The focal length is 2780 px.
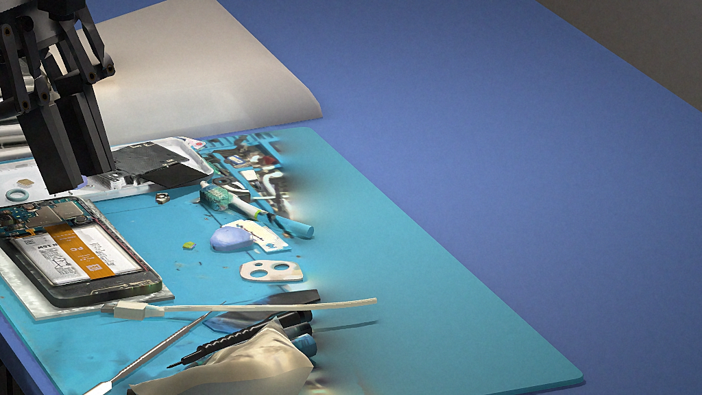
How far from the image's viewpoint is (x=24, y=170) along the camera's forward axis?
6.443 ft

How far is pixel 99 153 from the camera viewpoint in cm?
184.2

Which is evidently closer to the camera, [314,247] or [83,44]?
[314,247]

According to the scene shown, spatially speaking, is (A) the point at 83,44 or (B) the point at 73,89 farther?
(A) the point at 83,44

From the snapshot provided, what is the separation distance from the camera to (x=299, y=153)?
6.569 ft

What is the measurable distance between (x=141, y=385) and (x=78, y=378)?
0.071 m

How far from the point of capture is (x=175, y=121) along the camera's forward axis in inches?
79.83

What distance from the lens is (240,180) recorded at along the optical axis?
1.950 metres

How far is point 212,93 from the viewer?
2.042m

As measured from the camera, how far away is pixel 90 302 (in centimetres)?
175.1

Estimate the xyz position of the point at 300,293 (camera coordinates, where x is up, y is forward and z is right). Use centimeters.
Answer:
(-6.1, 177.4, -3.2)

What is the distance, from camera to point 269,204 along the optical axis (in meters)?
1.914

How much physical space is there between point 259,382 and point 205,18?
2.002 ft

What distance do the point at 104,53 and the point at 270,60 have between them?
0.253m

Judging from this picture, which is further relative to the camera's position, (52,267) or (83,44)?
(83,44)

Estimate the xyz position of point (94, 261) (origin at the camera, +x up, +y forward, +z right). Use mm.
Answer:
(-41, 1794, -165)

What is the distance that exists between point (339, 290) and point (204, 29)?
41.2 centimetres
